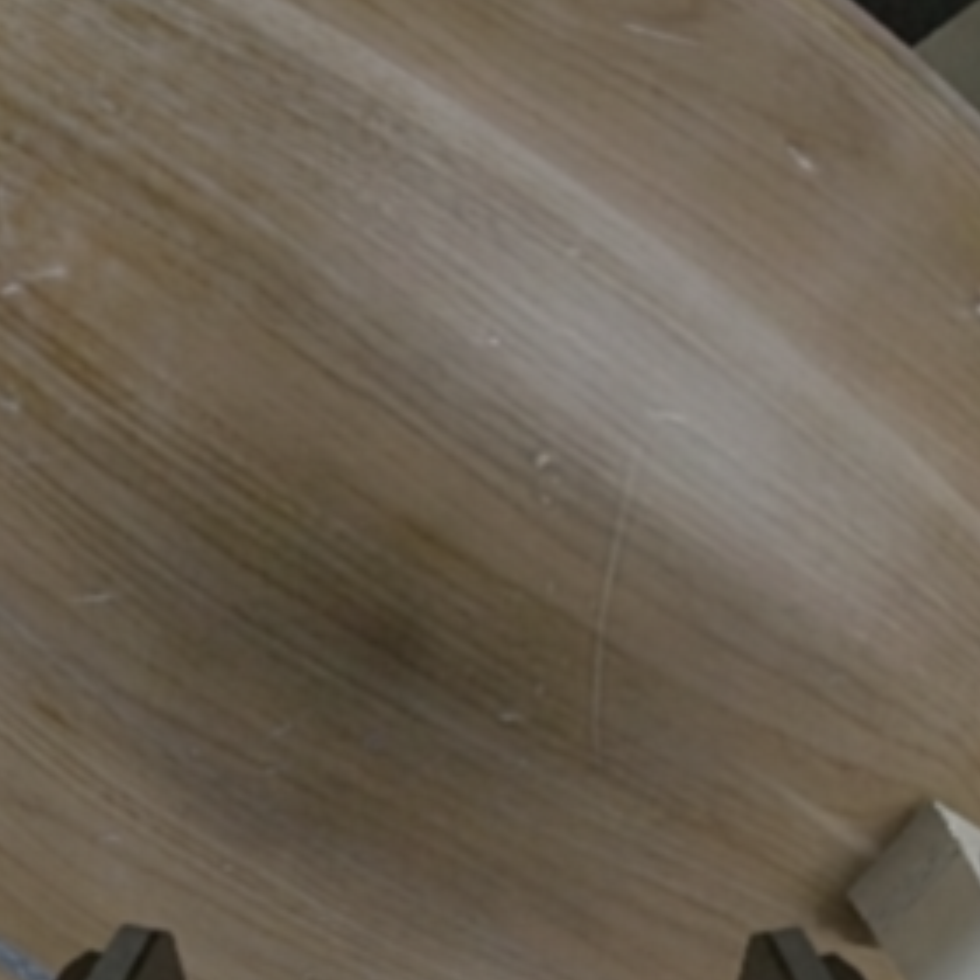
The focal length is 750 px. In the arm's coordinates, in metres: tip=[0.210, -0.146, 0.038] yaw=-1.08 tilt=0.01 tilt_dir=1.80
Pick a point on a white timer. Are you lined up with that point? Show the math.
White timer: pixel (950, 873)
Where the gripper would land: (469, 694)
Offset right in the picture ~ 0.151 m
Offset up in the picture ~ -0.061 m
Picture right, in the arm's axes = (cos(yaw), sin(yaw)) = (cos(-1.08), sin(-1.08)) = (0.471, -0.882)
Picture up, in the arm's axes = (-sin(yaw), cos(yaw)) = (0.882, 0.471)
Move = offset right * picture right + offset up * picture up = 0.151 * (0.471, -0.882) + (-0.061) * (0.882, 0.471) = (0.017, -0.162) m
Goal = tip + move = (0.210, -0.146) + (0.017, -0.162) = (0.227, -0.308) m
Length of the move = sqrt(0.017**2 + (-0.162)**2) = 0.163 m
Lined up (within 0.02 m)? 0.163 >= 0.02, so no
